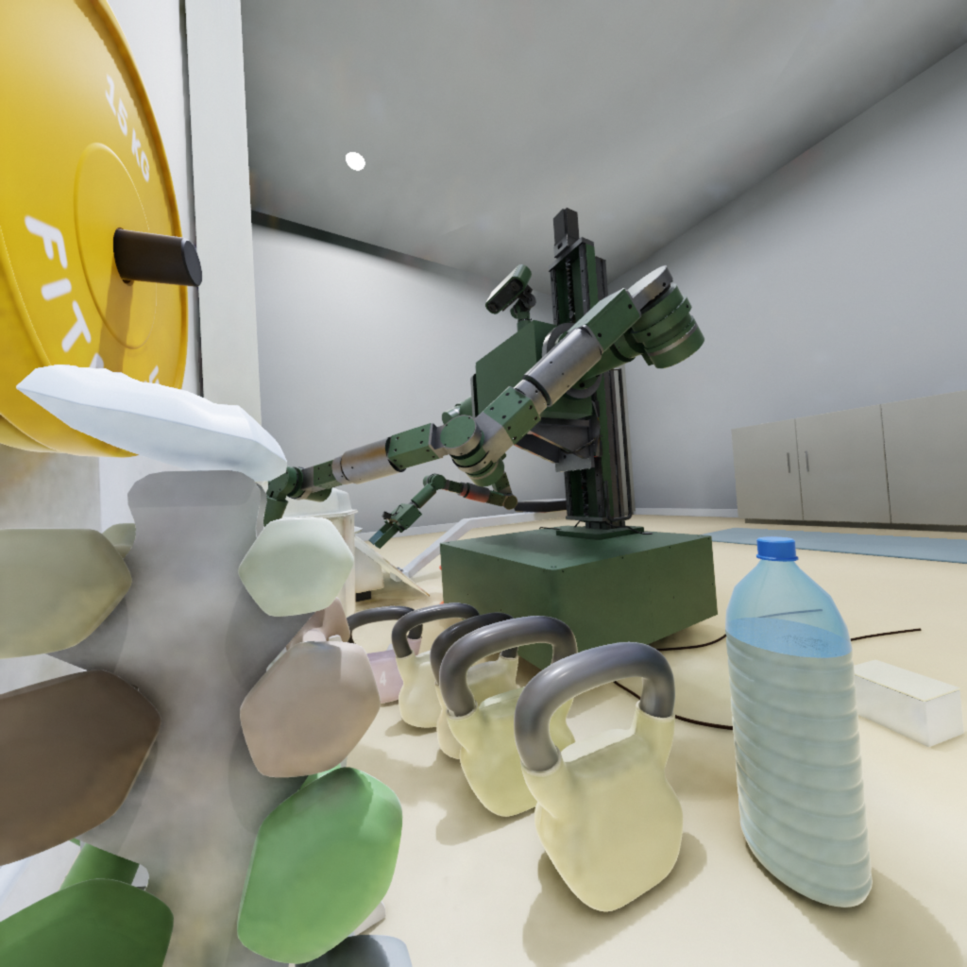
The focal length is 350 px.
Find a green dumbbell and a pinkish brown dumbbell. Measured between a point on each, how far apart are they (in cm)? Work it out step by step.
Green dumbbell: at (348, 822), depth: about 19.4 cm
Pinkish brown dumbbell: at (284, 714), depth: about 18.7 cm
Offset in the image plane: about 7.2 cm
Depth offset = 19.4 - 18.7 = 0.7 cm
Distance = sqrt(offset in the image plane^2 + depth offset^2) = sqrt(7.2^2 + 0.7^2) = 7.2 cm
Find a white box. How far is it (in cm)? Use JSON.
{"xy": [875, 682], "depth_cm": 52.2}
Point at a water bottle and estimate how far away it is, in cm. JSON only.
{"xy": [808, 716], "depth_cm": 30.9}
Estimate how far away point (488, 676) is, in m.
0.53
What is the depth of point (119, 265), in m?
0.37
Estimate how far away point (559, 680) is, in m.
0.33
